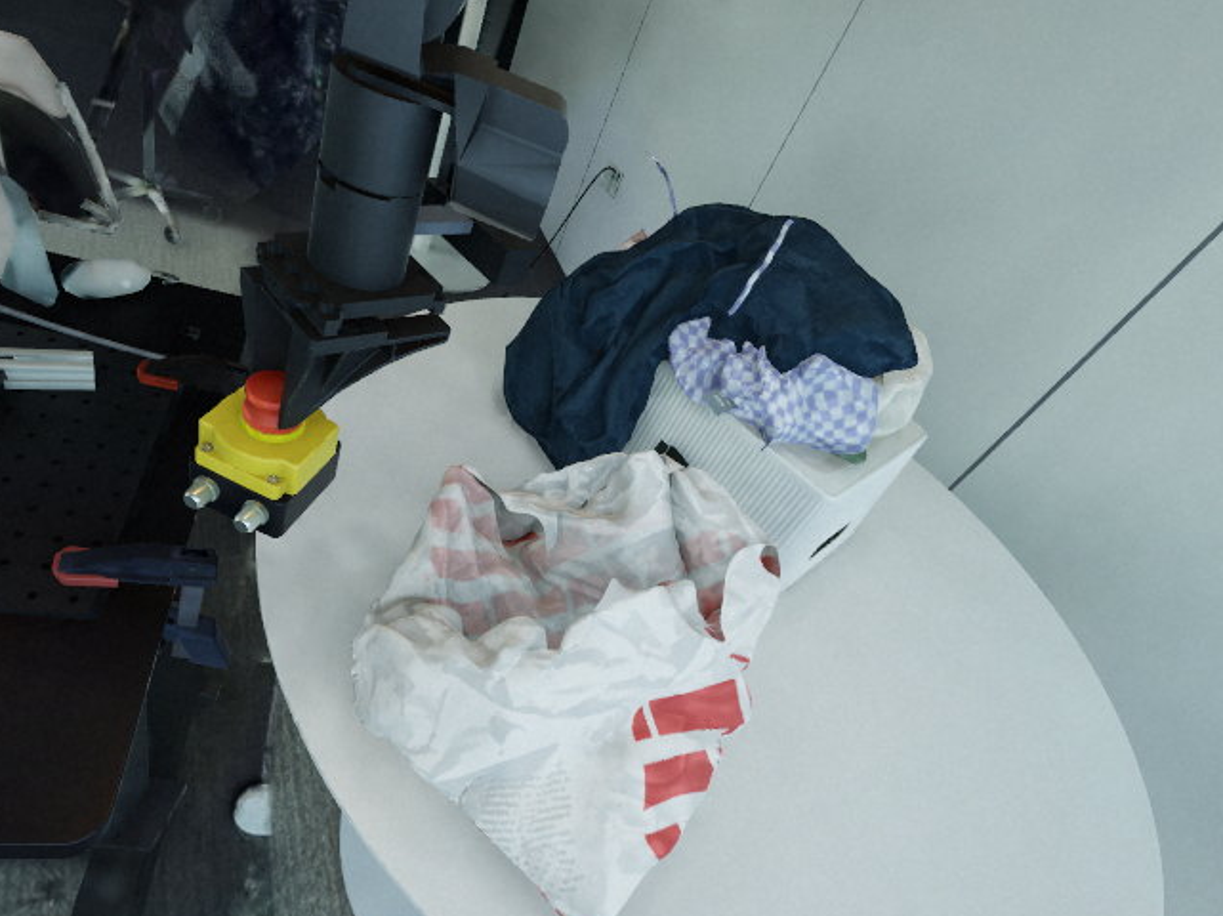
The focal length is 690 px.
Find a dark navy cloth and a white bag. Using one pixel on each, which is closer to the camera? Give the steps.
Dark navy cloth: at (601, 325), depth ≈ 71.3 cm
White bag: at (552, 588), depth ≈ 59.7 cm
Depths: 59.7 < 71.3
Closer to the camera: white bag
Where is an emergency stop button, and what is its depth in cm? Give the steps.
Position in the image: (298, 464)
Opposite edges: (208, 412), (307, 507)
Apparent span = sqrt((307 - 208)^2 + (507 - 412)^2) = 137 px
True span ≈ 8.9 cm
Distance from the camera = focal length * true span / apparent span = 690 * 8.9 / 137 = 44.8 cm
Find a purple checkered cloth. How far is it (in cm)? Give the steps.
Position in the image: (725, 376)
Opposite edges: (671, 363), (873, 430)
Apparent span = sqrt((873 - 671)^2 + (430 - 363)^2) = 213 px
True span ≈ 19.4 cm
Distance from the camera = focal length * true span / apparent span = 690 * 19.4 / 213 = 62.8 cm
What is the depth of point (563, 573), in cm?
58.7
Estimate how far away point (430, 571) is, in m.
0.522
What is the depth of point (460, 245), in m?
0.451
